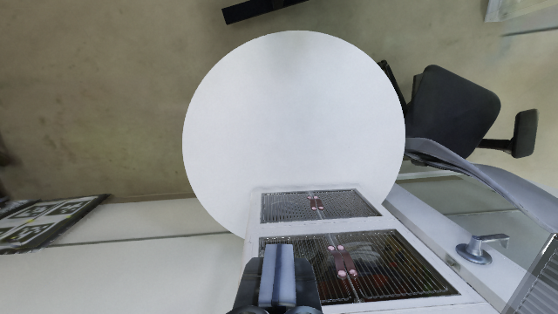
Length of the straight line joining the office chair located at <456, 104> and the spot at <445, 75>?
Around 16.3 cm.
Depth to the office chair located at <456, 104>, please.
Around 106.5 cm.
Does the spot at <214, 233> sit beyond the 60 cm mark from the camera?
Yes.
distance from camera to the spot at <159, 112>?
Around 143.5 cm.
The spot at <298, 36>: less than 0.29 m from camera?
No.
